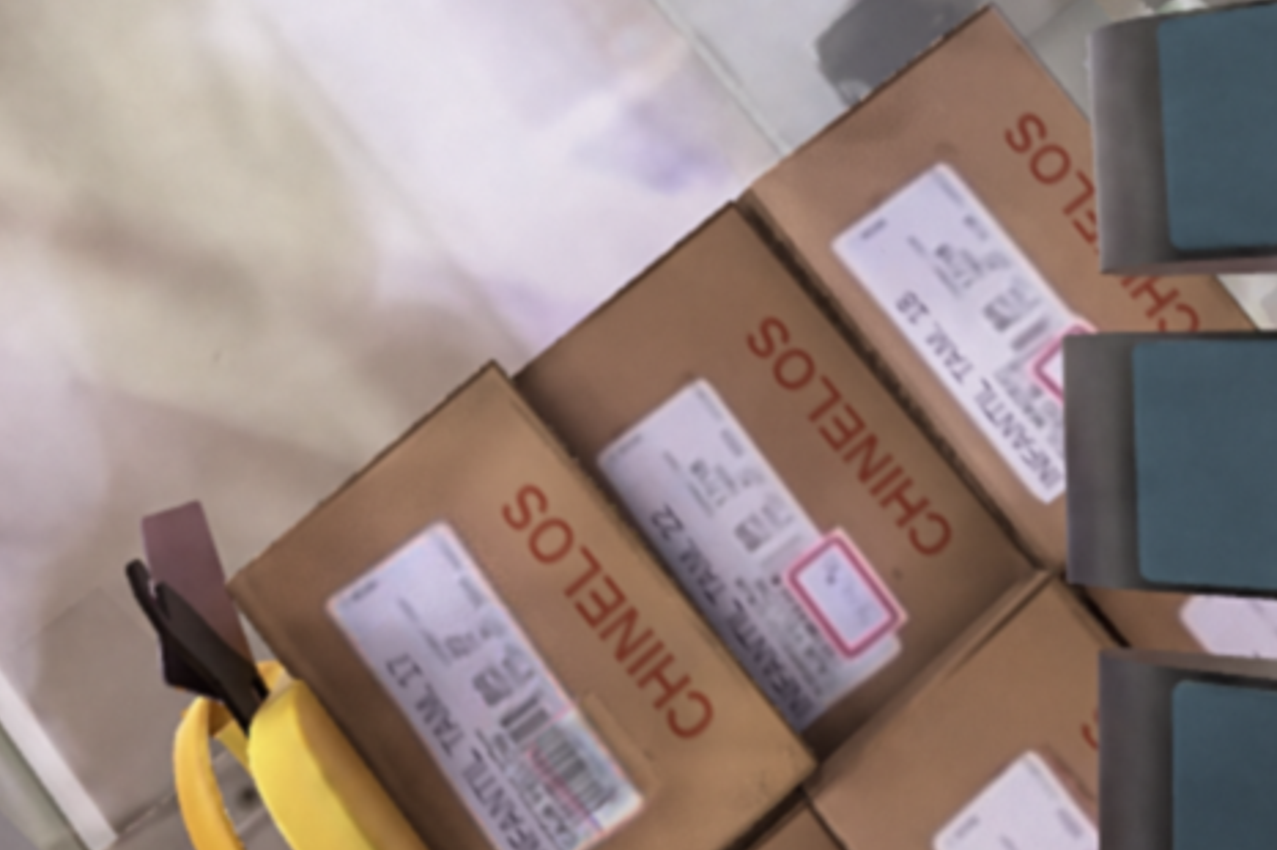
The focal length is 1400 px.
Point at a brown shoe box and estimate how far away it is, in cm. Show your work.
Pixel: (524, 719)
Edges: (386, 793), (664, 567)
Apparent span = sqrt((664 - 386)^2 + (793 - 567)^2) = 358 px
Actual span ≈ 6.4 cm
Depth = focal length * actual span / apparent span = 1400 * 6.4 / 358 = 25.0 cm
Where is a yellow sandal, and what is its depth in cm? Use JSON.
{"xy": [294, 727], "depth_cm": 22.9}
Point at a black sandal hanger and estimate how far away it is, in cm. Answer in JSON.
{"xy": [231, 673], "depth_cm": 25.2}
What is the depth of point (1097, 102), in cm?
14.1
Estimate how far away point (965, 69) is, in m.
0.281
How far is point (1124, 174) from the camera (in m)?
0.137
